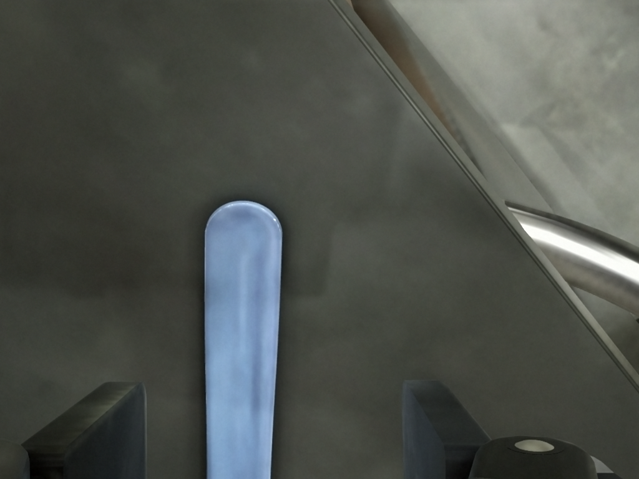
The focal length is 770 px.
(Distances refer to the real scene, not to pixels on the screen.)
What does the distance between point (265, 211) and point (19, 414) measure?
0.083 meters

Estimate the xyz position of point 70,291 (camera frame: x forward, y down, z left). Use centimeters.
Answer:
(17.1, 1.2, 5.5)

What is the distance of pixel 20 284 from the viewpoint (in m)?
0.170

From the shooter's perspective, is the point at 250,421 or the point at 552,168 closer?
the point at 250,421

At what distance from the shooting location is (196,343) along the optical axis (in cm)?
17.7

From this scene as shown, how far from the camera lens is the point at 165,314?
173 millimetres

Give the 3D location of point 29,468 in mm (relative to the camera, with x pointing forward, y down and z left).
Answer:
(79, 24, 30)

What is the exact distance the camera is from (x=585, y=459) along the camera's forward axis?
75 millimetres

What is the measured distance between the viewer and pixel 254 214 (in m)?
0.159

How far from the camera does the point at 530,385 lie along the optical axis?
18.3 cm

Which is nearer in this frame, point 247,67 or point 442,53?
point 247,67

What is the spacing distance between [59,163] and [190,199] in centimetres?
2.8

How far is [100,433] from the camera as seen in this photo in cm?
9.9

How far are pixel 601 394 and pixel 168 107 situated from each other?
0.121m

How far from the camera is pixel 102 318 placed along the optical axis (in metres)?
0.174

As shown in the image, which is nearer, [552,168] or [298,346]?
[298,346]

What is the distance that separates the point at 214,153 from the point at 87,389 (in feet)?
0.221

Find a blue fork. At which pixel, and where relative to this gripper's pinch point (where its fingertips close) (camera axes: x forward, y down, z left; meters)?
(228, 236), offset (0.037, -0.034, 0.012)
